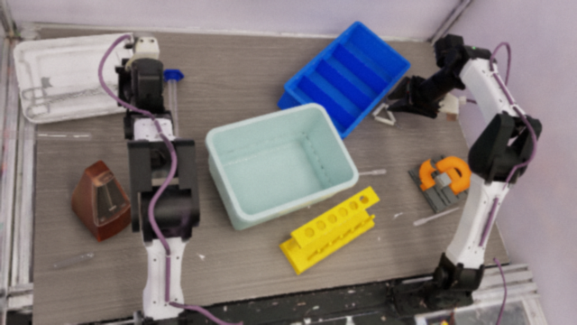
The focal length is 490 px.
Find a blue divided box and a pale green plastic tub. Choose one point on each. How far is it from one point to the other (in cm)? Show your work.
Blue divided box: at (361, 69), depth ≈ 133.9 cm
Pale green plastic tub: at (267, 179), depth ≈ 115.4 cm
Difference in the image plane ≈ 38.8 cm
Depth difference = 133.9 - 115.4 = 18.5 cm
Total distance = √(difference in the image plane² + depth difference²) = √(38.8² + 18.5²) = 43.0 cm
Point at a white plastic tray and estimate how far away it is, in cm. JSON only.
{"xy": [69, 70], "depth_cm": 113.9}
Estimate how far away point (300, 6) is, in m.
1.33
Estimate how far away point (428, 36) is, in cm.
156.6
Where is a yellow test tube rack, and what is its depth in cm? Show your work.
Pixel: (305, 255)
Opposite edges: (287, 258), (379, 199)
Span in pixels = √((379 - 287)² + (258 - 199)²) = 109 px
Physical span ≈ 24.6 cm
Distance = focal length · physical span / span in pixels = 490 · 24.6 / 109 = 110.6 cm
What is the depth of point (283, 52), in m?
1.34
